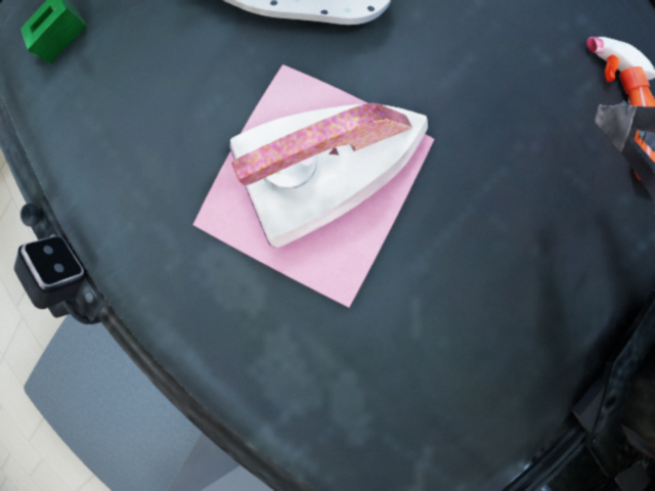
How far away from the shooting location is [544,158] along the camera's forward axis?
222 mm

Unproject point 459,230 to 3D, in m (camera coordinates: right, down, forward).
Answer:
(0.092, -0.010, 0.222)

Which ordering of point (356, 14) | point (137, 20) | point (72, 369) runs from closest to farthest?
point (356, 14), point (137, 20), point (72, 369)

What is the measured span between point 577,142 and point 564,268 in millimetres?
109

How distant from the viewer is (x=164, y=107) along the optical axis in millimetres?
216

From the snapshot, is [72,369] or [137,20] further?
[72,369]

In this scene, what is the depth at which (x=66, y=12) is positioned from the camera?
0.177 meters

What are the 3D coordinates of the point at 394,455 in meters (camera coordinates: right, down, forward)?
(0.053, 0.167, 0.226)

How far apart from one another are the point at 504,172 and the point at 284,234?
0.166m

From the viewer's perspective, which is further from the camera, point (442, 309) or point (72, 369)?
point (72, 369)

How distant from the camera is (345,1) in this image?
18.9 centimetres

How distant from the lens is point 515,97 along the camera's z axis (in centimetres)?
22.0

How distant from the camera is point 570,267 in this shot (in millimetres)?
224

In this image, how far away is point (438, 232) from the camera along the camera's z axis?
22.2 centimetres

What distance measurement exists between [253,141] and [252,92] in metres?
0.054

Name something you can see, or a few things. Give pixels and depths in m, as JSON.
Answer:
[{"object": "holder", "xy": [51, 19], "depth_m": 0.173}]

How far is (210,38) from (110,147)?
116mm

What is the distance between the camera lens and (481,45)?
0.218 m
